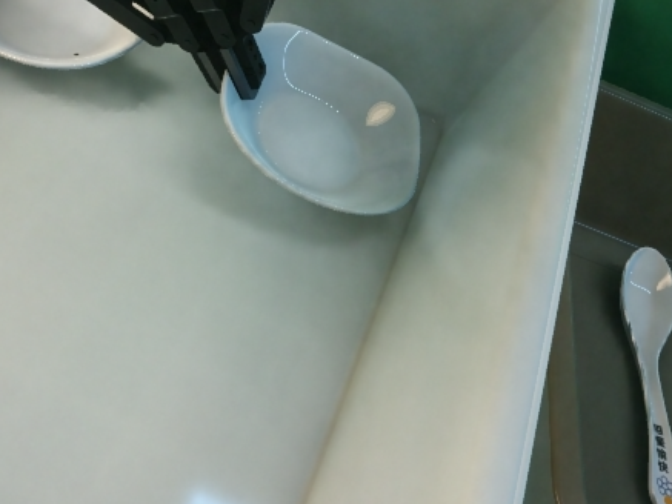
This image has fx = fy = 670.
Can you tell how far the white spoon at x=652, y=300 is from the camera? 43.8 centimeters
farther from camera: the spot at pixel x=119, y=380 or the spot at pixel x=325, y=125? the spot at pixel x=325, y=125
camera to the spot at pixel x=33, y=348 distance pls 30.8 centimeters
